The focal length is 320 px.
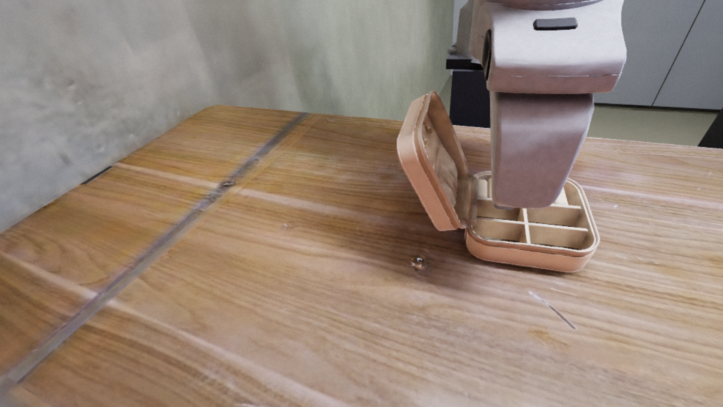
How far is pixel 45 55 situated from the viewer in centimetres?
40.5

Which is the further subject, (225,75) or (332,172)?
(225,75)

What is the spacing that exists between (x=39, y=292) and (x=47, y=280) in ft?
0.047

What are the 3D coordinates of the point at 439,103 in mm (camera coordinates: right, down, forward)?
(73, -93, 301)

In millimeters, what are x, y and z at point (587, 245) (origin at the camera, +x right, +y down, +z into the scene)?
(186, 35, 265)

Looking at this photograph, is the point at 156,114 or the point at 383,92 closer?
the point at 156,114

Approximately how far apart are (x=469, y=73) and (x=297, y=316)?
570mm

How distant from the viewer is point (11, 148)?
391 mm

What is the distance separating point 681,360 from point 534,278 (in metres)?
0.095

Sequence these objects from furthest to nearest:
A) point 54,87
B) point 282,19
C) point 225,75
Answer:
point 282,19, point 225,75, point 54,87

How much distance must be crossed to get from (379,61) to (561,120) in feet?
4.349

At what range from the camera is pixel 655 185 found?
333 mm

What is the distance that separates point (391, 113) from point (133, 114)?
4.160ft

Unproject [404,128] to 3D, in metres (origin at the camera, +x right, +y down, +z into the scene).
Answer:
(0.034, -0.058, 0.252)

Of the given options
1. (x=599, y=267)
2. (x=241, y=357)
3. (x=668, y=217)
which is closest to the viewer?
(x=241, y=357)

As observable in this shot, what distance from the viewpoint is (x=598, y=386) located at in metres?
0.203

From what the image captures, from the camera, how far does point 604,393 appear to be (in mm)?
200

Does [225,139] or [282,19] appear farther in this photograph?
[282,19]

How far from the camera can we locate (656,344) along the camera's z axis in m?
0.218

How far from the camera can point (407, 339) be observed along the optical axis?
9.41 inches

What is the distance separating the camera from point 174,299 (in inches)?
11.38

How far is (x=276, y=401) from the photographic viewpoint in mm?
217

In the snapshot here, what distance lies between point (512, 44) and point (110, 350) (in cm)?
35.9
